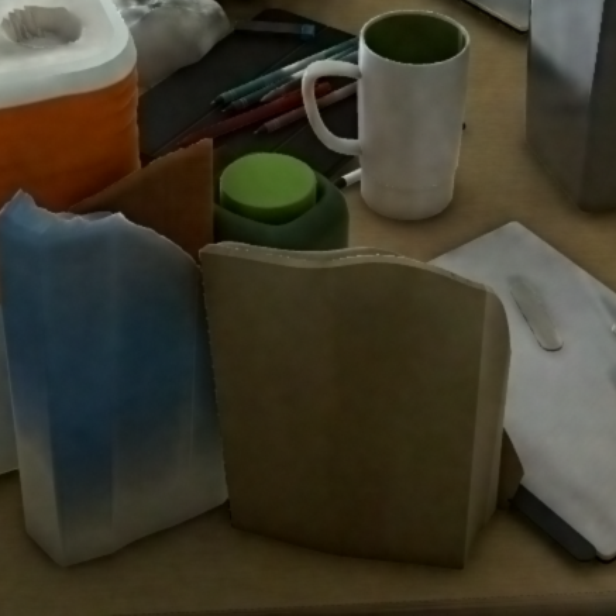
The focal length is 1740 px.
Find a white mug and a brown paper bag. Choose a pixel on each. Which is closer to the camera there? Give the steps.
White mug: at (416, 143), depth ≈ 131.4 cm
Brown paper bag: at (410, 427), depth ≈ 100.4 cm
Comparison: 100.4 < 131.4
Closer: brown paper bag
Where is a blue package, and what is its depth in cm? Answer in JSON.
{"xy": [144, 375], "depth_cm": 98.9}
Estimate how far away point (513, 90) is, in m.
1.531
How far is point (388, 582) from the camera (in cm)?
105.1
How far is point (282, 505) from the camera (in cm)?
105.5
